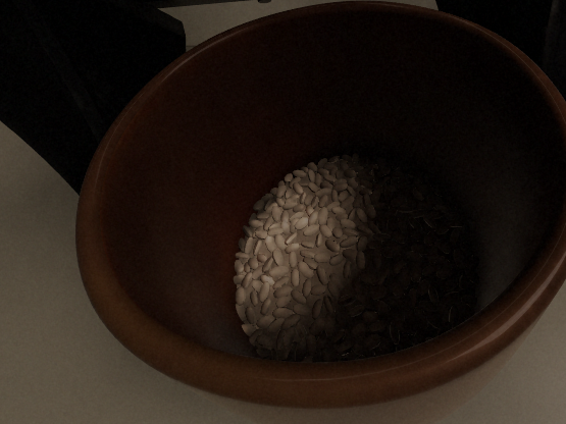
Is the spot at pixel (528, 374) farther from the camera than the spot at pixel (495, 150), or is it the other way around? spot at pixel (528, 374)
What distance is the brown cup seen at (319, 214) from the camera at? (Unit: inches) 3.3
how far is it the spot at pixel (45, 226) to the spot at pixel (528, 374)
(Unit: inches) 8.0
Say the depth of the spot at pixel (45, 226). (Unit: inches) 6.8
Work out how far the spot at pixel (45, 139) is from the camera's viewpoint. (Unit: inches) 2.3
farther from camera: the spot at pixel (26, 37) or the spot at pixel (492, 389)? spot at pixel (492, 389)
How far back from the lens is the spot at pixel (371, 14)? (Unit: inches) 2.0
